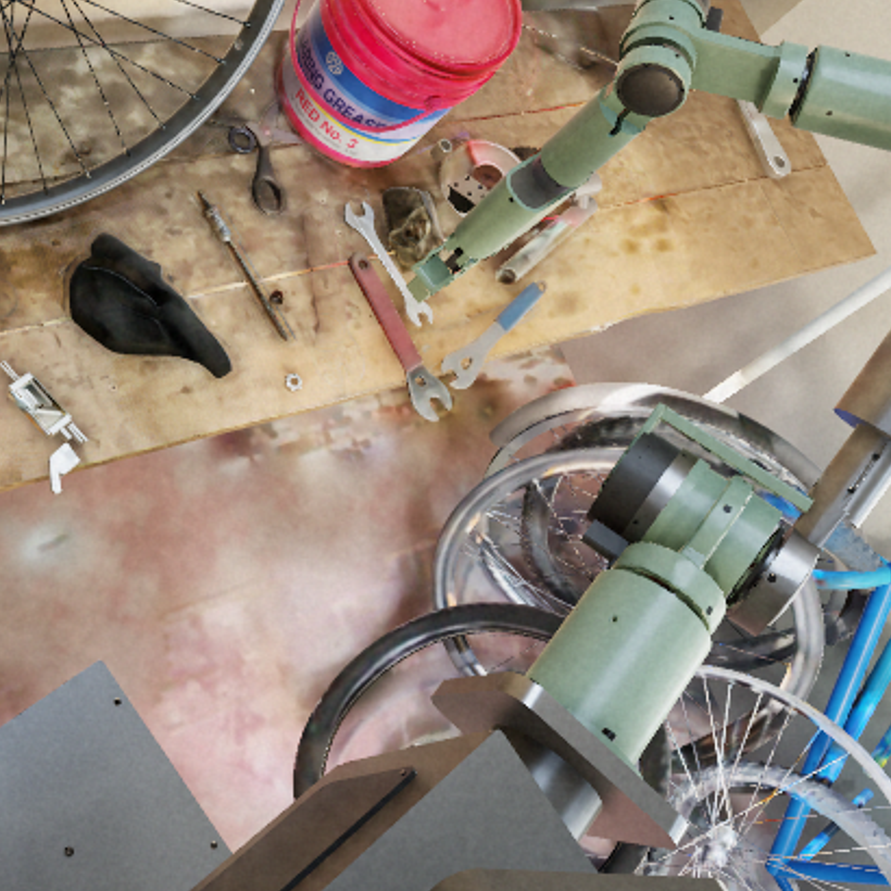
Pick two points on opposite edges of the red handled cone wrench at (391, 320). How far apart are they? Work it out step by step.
True size ≈ 17.4 cm
Endpoints: (357, 252), (430, 398)
Size in pixels = √((430 − 357)² + (398 − 252)²) = 163 px
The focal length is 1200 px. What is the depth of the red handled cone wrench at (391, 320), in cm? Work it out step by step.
Distance = focal length × true size ÷ size in pixels = 1200 × 17.4 ÷ 163 = 128.1 cm
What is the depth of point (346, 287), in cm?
125.4
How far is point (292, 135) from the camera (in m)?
1.284
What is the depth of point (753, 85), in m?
0.918
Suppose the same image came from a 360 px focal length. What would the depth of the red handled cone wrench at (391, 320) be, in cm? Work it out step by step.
Distance = focal length × true size ÷ size in pixels = 360 × 17.4 ÷ 163 = 38.4 cm
